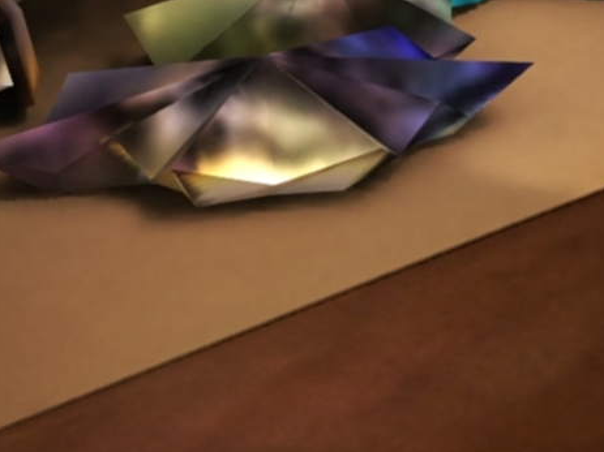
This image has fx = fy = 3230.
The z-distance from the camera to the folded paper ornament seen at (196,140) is 537mm.
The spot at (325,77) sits 551mm from the camera.
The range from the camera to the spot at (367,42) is 569mm.
